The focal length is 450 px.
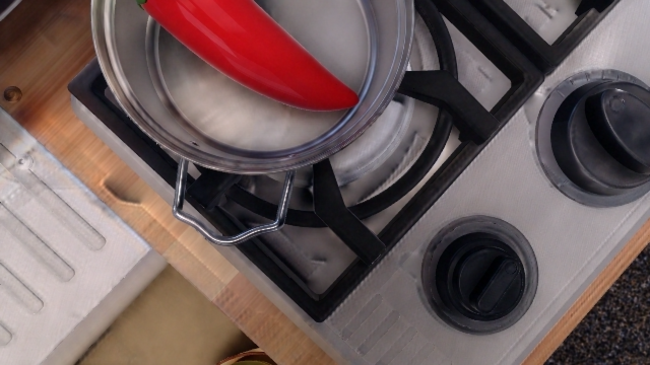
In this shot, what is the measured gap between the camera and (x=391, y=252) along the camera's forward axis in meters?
0.188

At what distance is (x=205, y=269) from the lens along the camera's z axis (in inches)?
7.70

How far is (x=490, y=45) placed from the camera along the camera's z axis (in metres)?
0.184

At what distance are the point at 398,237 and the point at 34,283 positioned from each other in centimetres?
15.4

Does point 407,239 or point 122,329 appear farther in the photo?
point 122,329

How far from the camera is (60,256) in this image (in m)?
0.193

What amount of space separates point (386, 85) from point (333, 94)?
20mm

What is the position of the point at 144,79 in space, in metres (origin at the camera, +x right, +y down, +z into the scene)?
(-0.062, -0.036, 0.156)

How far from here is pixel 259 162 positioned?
0.462 feet

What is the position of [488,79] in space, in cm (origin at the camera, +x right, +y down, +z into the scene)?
(6.9, -4.4, 19.2)

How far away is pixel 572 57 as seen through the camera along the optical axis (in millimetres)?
194

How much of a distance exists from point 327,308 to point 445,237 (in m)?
0.056

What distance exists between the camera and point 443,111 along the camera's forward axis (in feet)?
0.579

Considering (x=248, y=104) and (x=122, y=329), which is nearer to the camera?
(x=248, y=104)

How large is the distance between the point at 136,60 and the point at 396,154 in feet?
0.343

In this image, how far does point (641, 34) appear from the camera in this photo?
0.196 metres

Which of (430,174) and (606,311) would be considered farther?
(606,311)
